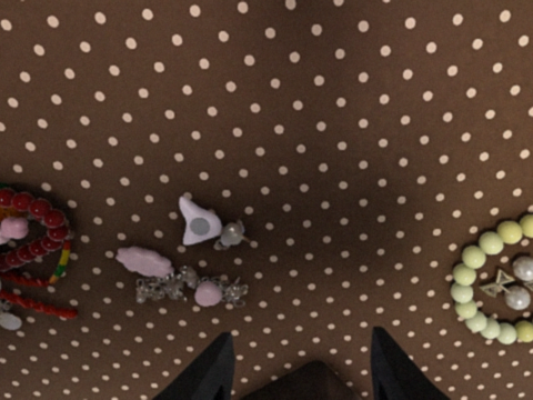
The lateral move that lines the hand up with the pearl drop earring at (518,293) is ten centimetres to the right.
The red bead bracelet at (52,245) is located twelve centimetres from the end effector's fingertips.
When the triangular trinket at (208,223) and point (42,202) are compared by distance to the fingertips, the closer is the triangular trinket at (208,223).
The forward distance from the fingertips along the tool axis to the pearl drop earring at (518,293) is six centimetres.
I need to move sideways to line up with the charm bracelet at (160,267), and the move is seven centimetres to the left.
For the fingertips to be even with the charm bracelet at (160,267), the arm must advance six centimetres.
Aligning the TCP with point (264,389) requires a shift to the left.
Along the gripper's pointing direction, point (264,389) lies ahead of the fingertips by six centimetres.
